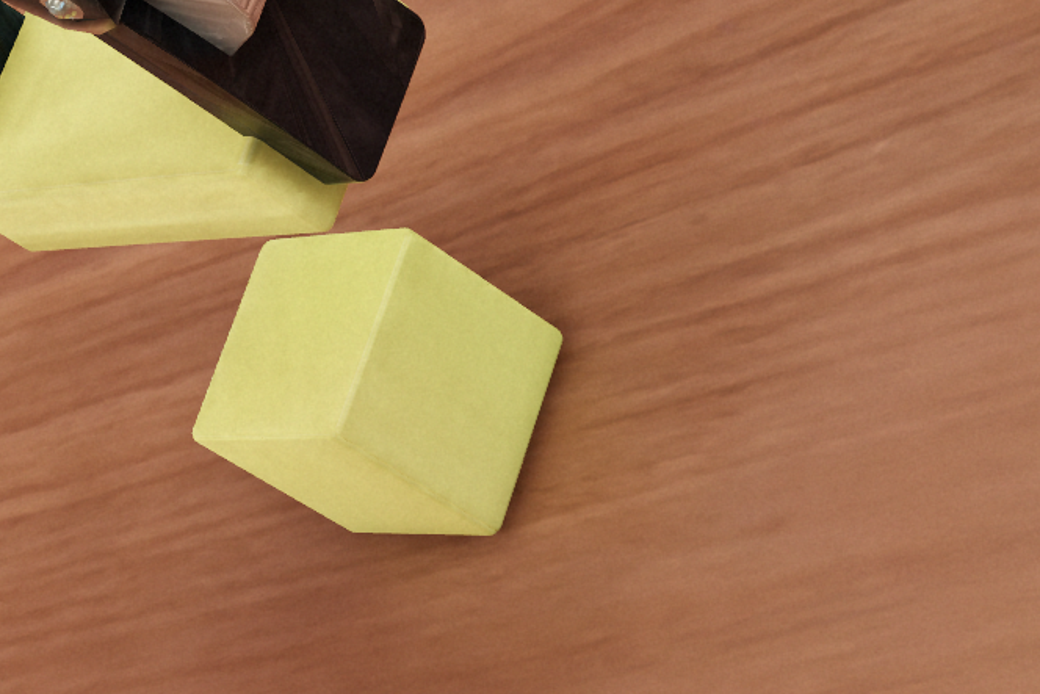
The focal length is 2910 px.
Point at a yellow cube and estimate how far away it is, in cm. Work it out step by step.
Pixel: (411, 442)
Edge pixels: (233, 324), (530, 437)
Apparent span = √((530 - 233)² + (437 - 324)²) = 318 px
True span ≈ 4.0 cm
Depth = focal length · true span / apparent span = 2910 · 4.0 / 318 = 36.6 cm
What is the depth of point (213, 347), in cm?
42.9
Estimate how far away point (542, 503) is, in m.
0.362
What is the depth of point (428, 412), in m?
0.356
